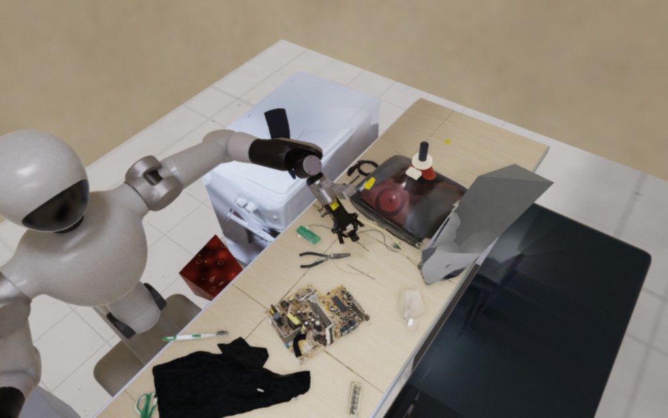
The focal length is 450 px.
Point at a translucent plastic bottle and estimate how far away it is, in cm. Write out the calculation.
Position in the image: (409, 308)
Endpoints: (399, 307), (424, 307)
Apparent size = 424 − 399 = 25 px
Real size ≈ 7.8 cm
Distance = focal length × real size / apparent size = 450 × 7.8 / 25 = 140.4 cm
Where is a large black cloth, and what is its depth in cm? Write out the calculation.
Position in the image: (198, 383)
Endpoints: (154, 384), (310, 384)
Apparent size = 310 − 154 = 156 px
Real size ≈ 43.7 cm
Distance = focal length × real size / apparent size = 450 × 43.7 / 156 = 126.1 cm
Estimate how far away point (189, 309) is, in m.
2.00
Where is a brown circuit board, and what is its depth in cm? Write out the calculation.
Position in the image: (317, 309)
Endpoints: (280, 338), (351, 293)
Apparent size = √((351 − 280)² + (338 − 293)²) = 84 px
Real size ≈ 25.5 cm
Distance = focal length × real size / apparent size = 450 × 25.5 / 84 = 136.6 cm
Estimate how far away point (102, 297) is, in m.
1.13
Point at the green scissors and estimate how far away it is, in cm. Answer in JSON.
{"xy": [143, 413], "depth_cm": 119.3}
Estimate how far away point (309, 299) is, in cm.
133.4
